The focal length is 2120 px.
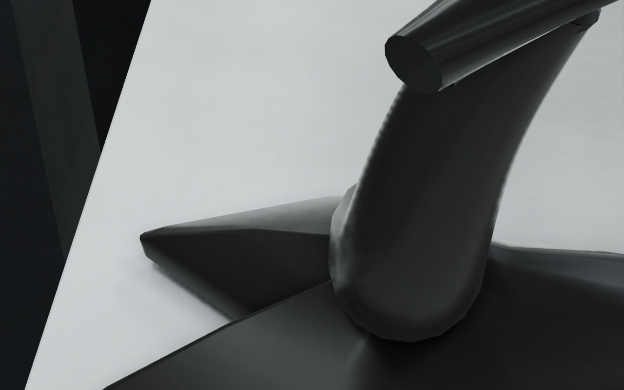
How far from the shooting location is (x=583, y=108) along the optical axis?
65.6cm

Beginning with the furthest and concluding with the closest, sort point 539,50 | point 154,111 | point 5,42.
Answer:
point 5,42, point 154,111, point 539,50

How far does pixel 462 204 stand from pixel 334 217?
8.3 centimetres

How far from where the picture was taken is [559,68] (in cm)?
47.0

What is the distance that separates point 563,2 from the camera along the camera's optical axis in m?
0.42

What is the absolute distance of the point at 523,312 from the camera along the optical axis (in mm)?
534

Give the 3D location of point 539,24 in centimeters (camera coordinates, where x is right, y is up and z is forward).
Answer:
(4.5, 3.4, 41.7)

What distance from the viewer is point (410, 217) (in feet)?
1.58

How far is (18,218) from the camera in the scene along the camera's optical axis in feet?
4.41

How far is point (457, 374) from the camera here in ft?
1.72

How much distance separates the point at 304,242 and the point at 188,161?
3.90 inches

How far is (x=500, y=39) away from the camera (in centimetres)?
41.2

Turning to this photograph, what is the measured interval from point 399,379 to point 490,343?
0.082 ft

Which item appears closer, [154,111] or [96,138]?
[154,111]

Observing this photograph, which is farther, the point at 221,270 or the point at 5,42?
the point at 5,42

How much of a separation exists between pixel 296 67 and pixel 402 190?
22.2 cm

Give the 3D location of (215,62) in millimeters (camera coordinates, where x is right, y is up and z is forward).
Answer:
(-32, 44, 704)

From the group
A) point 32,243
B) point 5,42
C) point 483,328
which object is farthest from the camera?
point 32,243

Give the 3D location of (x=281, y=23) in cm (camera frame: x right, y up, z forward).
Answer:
(-1.1, 5.8, 72.2)

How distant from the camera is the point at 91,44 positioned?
1.85 meters

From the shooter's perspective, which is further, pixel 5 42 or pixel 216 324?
pixel 5 42

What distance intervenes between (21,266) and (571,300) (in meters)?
0.87

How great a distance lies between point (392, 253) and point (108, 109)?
141.7 cm
